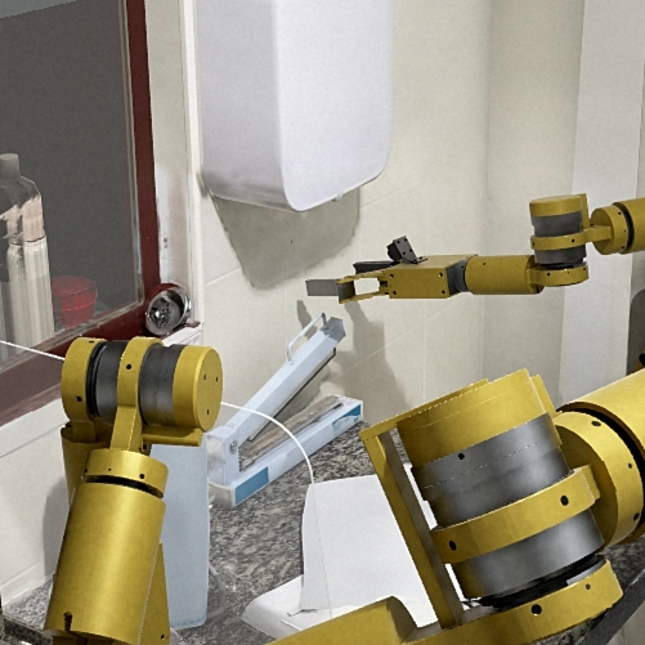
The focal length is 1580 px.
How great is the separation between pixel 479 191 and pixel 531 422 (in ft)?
5.327

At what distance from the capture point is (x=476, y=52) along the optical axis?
2485 mm

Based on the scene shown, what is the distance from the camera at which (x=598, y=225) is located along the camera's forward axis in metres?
1.956

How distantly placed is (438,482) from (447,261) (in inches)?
42.06

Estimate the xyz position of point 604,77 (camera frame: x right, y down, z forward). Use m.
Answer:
(0.430, -0.373, 2.424)

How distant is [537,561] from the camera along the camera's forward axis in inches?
38.25

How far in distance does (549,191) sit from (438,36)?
0.334 m

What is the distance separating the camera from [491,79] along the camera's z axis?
8.327 feet

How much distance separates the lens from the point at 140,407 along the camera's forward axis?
1.119 meters

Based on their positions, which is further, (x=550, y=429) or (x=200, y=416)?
(x=200, y=416)

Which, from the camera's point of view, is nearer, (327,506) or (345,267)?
(327,506)

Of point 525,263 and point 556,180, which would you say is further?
point 556,180

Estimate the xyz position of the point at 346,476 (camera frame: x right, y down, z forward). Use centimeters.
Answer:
(3.2, 20.4, 208.8)

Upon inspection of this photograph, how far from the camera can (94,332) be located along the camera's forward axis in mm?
1933

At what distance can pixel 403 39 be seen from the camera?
7.521 feet

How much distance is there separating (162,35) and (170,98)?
0.076 m

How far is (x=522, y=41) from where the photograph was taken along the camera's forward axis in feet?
8.158

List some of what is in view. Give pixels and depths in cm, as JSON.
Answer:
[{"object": "pale blue heat sealer", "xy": [278, 399], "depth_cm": 207.8}]
